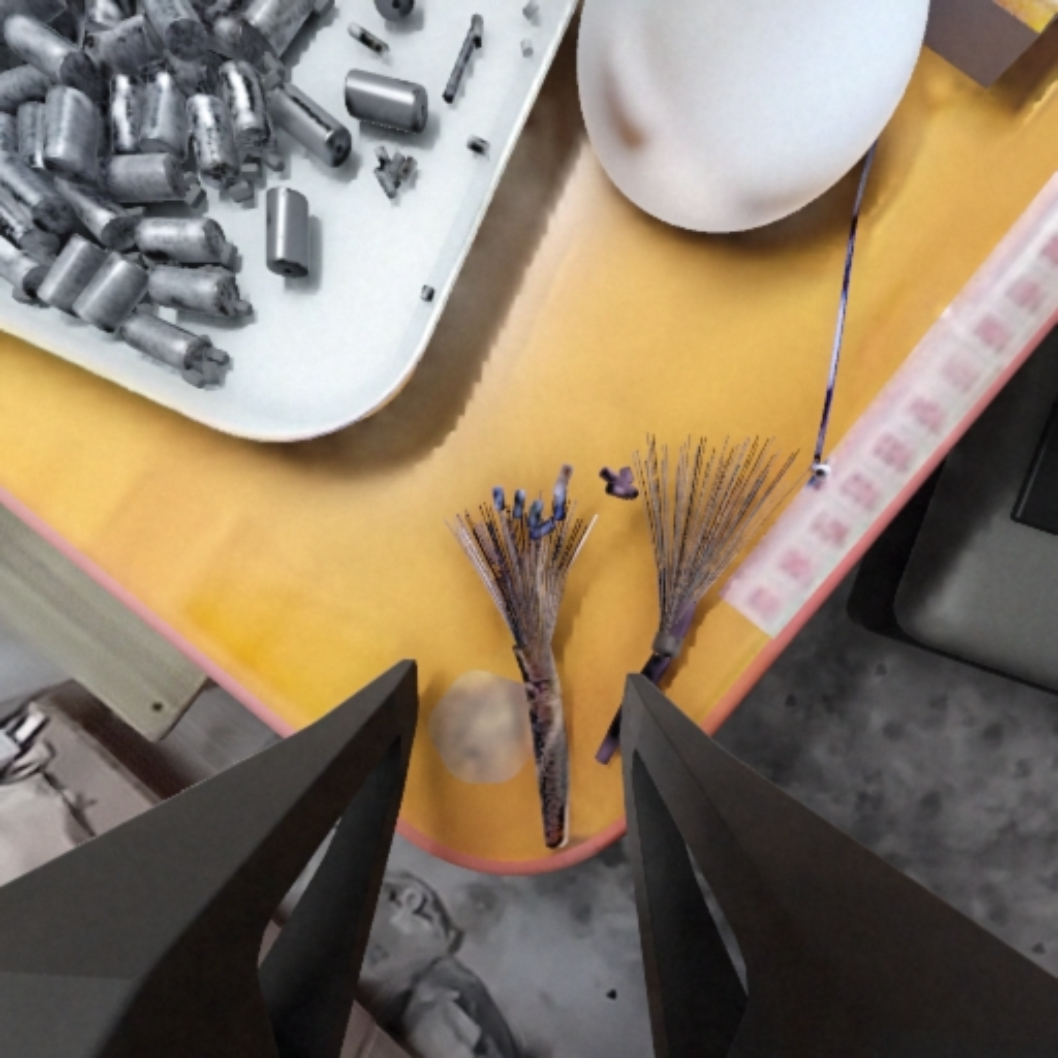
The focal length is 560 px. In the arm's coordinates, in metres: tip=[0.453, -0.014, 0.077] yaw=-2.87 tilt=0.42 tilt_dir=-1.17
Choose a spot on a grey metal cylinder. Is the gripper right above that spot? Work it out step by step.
Grey metal cylinder: pixel (191, 294)
Going straight down, the gripper lands at: (523, 680)
Gap right in the image: about -0.071 m
Gap up in the image: about 0.076 m
Image right, in the arm's axes = (cos(yaw), sin(yaw)) = (cos(-2.87), sin(-2.87)) = (-0.963, -0.268)
Image up, in the arm's axes = (-sin(yaw), cos(yaw)) = (0.268, -0.963)
Move = gap right * image right + gap up * image up = -0.071 * (-0.963, -0.268) + 0.076 * (0.268, -0.963) = (0.089, -0.054) m
New position = tip + move = (0.453, -0.014) + (0.089, -0.054) = (0.542, -0.068) m
Length of the move = sqrt(0.089^2 + (-0.054)^2) = 0.104 m
Lined up (within 0.02 m)? 0.104 >= 0.02, so no
